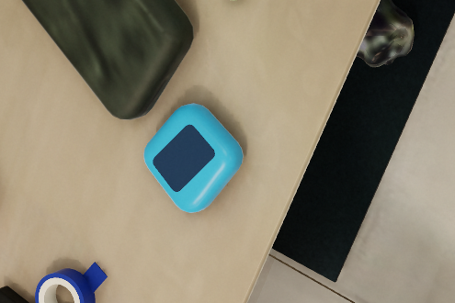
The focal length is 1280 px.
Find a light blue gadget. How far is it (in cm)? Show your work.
Position in the image: (190, 143)
Edges: (161, 126), (223, 188)
Apparent size = sqrt((223 - 161)^2 + (188 - 126)^2) = 88 px
Physical size ≈ 6.8 cm
Depth = focal length * physical size / apparent size = 1280 * 6.8 / 88 = 98.9 cm
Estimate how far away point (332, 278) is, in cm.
181.3
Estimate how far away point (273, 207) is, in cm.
99.8
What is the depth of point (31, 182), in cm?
109.6
